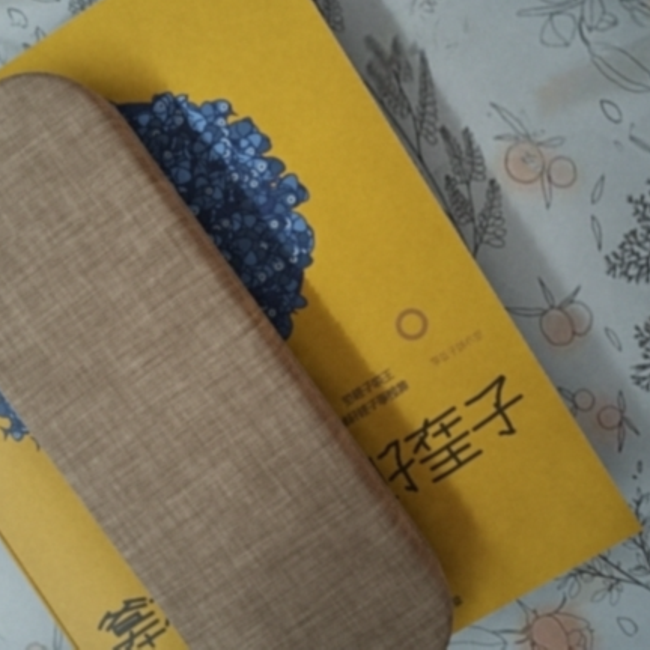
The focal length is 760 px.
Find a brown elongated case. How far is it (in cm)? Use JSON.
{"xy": [283, 503], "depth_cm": 17.4}
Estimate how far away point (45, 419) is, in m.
0.175
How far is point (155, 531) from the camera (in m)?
0.176
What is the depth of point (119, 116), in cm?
18.1
